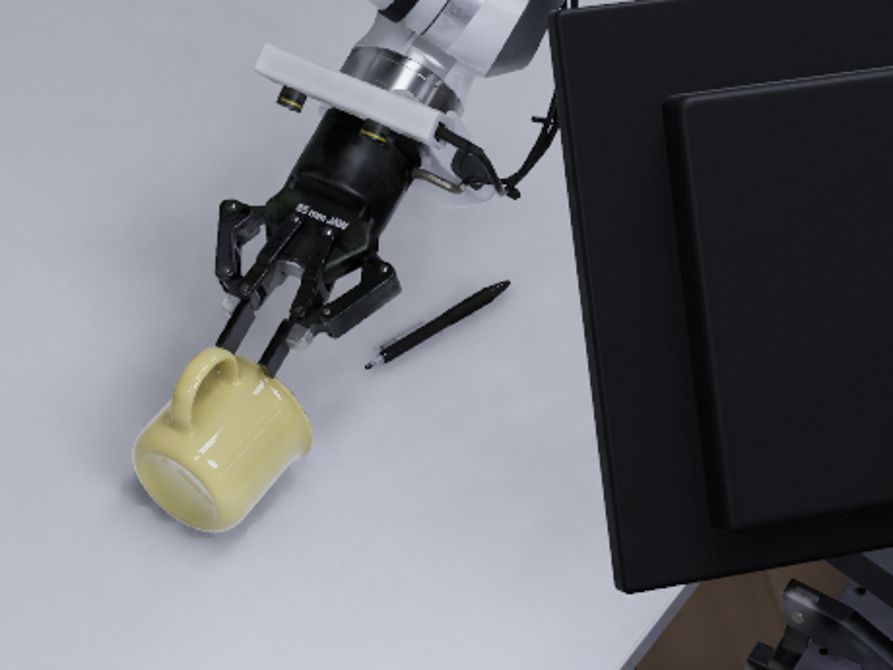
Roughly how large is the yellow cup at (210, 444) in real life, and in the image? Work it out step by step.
Real span ≈ 11.8 cm
Opposite edges: (155, 501), (277, 378)
Span in pixels = √((277 - 155)² + (501 - 378)²) = 173 px
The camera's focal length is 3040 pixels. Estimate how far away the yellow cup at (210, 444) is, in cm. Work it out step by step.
Depth = focal length · real span / span in pixels = 3040 · 11.8 / 173 = 207.4 cm
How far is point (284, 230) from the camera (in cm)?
202.4
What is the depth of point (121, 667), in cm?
194.9
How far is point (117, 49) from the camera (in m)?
2.411
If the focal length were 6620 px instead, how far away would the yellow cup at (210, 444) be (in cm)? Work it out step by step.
Depth = focal length · real span / span in pixels = 6620 · 11.8 / 173 = 451.5 cm
